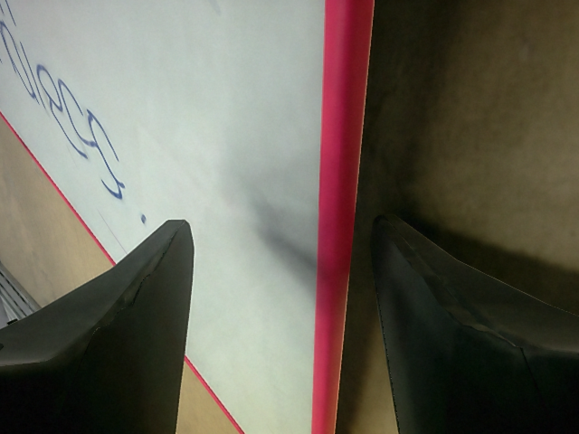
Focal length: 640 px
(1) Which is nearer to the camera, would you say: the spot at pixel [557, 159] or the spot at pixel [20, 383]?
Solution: The spot at pixel [20, 383]
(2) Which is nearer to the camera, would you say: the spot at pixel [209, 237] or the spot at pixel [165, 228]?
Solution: The spot at pixel [165, 228]
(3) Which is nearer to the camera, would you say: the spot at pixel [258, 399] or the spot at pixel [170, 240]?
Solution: The spot at pixel [170, 240]
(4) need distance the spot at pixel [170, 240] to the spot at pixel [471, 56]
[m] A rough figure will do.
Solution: About 0.07 metres
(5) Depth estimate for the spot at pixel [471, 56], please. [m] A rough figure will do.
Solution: About 0.12 metres
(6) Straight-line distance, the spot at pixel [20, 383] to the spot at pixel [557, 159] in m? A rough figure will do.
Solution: About 0.09 metres
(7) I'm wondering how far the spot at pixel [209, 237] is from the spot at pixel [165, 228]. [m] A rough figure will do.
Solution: About 0.05 metres
